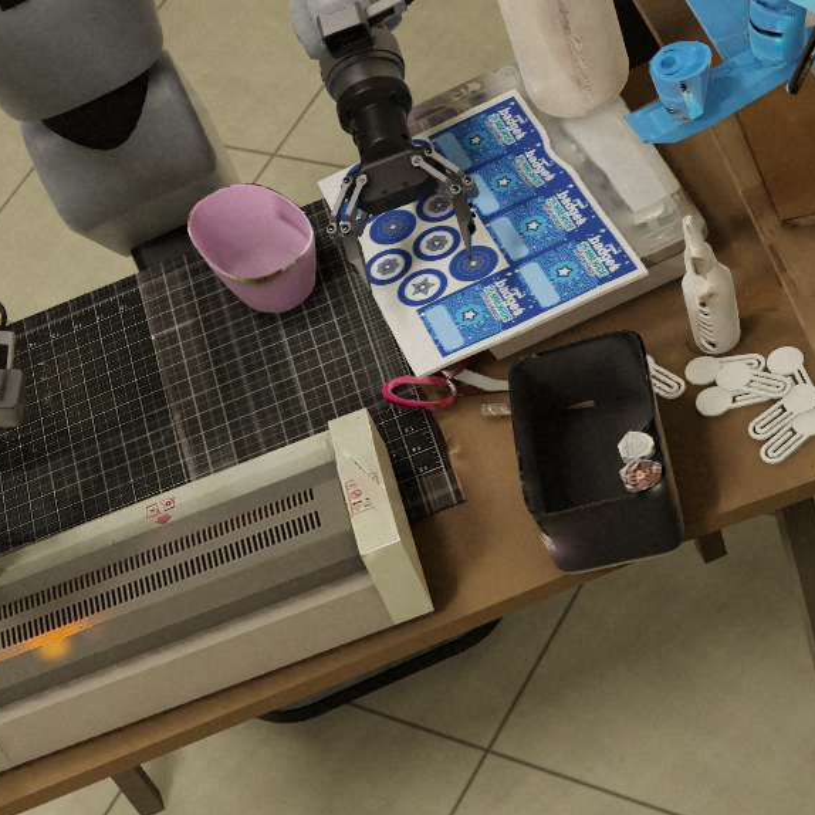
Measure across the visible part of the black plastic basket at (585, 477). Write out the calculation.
Physical size: about 19.7 cm
Edge pixels: (566, 343), (616, 564)
Size in the image = sqrt((616 - 566)^2 + (564 - 343)^2) = 227 px
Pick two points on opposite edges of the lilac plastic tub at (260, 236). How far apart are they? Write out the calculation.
Physical size: about 10.2 cm
Edge pixels: (221, 280), (298, 204)
Size in the image = sqrt((298 - 221)^2 + (280 - 204)^2) = 108 px
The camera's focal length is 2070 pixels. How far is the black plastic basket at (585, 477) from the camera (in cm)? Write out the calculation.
Depth = focal length * physical size / size in the image = 2070 * 19.7 / 227 = 179.6 cm
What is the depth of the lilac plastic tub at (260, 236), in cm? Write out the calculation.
Depth = focal length * physical size / size in the image = 2070 * 10.2 / 108 = 195.5 cm
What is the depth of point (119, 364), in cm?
202.1
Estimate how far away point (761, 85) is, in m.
1.75
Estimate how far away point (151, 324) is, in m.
2.04
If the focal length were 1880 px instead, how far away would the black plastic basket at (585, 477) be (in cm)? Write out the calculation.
Depth = focal length * physical size / size in the image = 1880 * 19.7 / 227 = 163.2 cm
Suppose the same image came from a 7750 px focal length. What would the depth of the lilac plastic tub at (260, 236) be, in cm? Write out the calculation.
Depth = focal length * physical size / size in the image = 7750 * 10.2 / 108 = 731.9 cm
